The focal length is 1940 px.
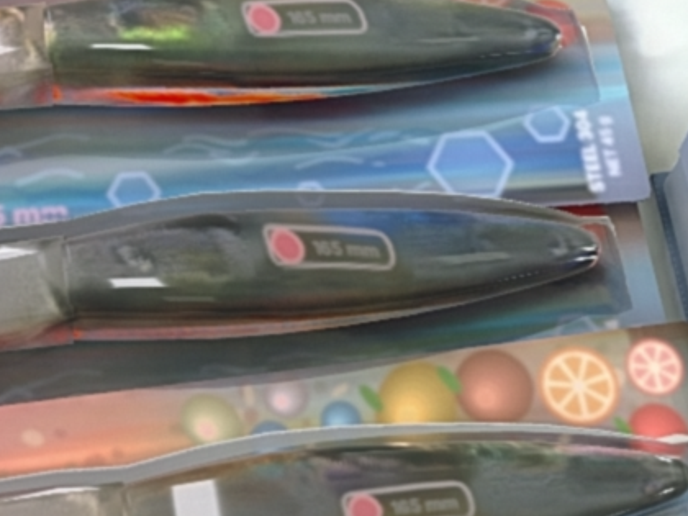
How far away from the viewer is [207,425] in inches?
16.45

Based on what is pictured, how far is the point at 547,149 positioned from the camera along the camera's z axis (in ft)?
1.49

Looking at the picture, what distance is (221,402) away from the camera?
42.0 centimetres

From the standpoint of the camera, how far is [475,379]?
0.43m

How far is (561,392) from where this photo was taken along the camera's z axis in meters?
0.43

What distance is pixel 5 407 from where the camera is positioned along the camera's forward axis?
412 millimetres
